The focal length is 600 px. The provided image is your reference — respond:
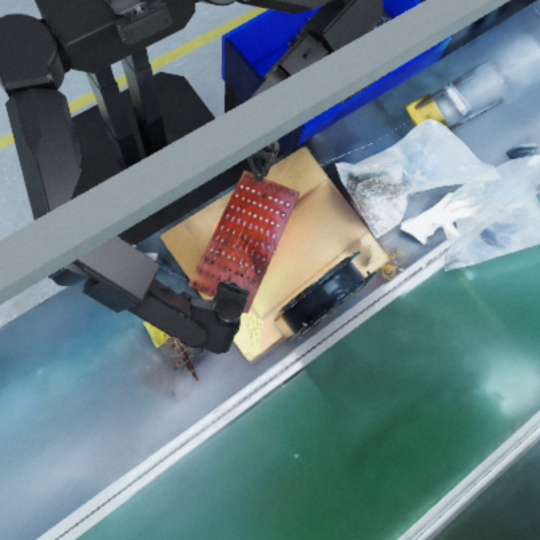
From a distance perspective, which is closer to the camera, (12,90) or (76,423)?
(12,90)

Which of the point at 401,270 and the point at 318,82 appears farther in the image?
the point at 401,270

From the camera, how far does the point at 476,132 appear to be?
5.288 feet

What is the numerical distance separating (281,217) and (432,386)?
0.540 m

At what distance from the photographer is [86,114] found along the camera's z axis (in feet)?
6.894

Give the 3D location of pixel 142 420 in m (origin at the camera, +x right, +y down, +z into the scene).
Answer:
(-0.274, 0.323, 1.363)

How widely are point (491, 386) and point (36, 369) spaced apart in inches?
40.97

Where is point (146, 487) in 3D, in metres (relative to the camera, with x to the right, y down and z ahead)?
(-0.258, 0.455, 1.336)

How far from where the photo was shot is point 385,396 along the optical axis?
1.420 metres

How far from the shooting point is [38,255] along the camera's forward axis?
0.534 meters

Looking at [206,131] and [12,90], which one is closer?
[206,131]

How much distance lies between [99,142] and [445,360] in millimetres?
1351

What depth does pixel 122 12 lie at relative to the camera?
1056mm

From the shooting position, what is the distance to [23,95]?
1.050m

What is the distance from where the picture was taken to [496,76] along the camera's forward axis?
166.4cm

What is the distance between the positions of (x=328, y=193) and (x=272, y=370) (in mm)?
462

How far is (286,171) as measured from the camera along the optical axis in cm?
152.8
